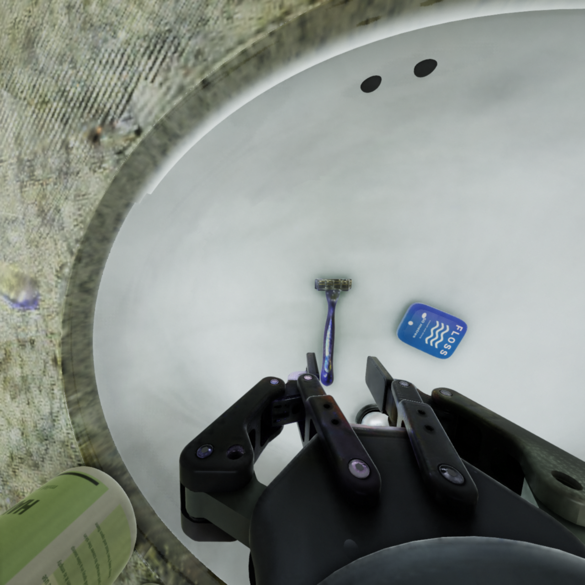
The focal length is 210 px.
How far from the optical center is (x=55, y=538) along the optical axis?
0.10m

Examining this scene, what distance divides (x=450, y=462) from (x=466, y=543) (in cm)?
4.3

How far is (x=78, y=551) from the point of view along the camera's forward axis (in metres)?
0.10

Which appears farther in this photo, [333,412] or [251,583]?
[333,412]

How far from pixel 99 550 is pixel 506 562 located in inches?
6.87

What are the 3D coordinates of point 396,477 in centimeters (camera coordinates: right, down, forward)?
(3.2, 5.7, 6.4)

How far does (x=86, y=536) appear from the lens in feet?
0.34

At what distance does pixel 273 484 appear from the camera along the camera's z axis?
62 millimetres

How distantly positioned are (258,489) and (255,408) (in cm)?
2.8

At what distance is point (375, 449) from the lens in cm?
7.4

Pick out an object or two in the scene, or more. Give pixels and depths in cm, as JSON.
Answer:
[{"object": "blue dental floss container", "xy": [438, 326], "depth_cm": 20.1}, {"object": "purple-blue razor", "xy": [334, 294], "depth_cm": 21.9}]

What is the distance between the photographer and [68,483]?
116 mm

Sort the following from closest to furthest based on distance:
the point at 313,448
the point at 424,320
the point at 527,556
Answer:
the point at 527,556, the point at 313,448, the point at 424,320

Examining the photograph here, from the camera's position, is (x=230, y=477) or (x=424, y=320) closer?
(x=230, y=477)

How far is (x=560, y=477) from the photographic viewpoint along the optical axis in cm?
6.6

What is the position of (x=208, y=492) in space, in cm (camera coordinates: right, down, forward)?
(-2.6, 6.1, 6.3)

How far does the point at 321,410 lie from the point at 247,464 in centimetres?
3.2

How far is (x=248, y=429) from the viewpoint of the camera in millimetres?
85
